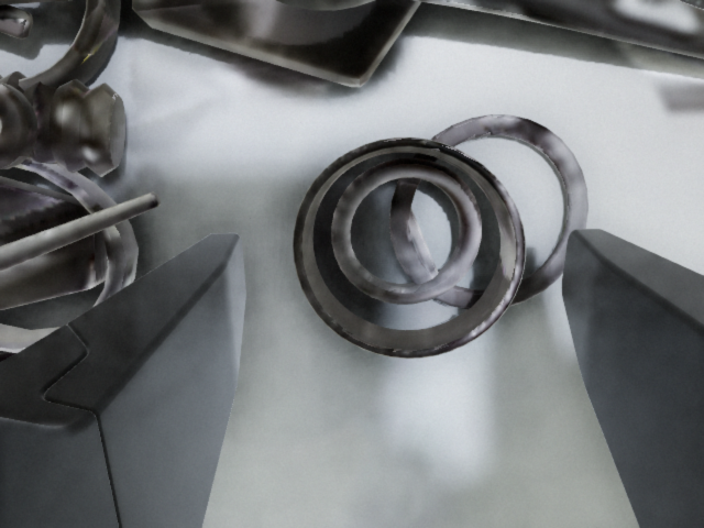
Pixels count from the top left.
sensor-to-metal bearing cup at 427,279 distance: 0.130 meters.
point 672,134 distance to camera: 0.130 meters.
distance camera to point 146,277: 0.091 meters.
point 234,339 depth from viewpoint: 0.103 meters.
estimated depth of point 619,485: 0.140 meters.
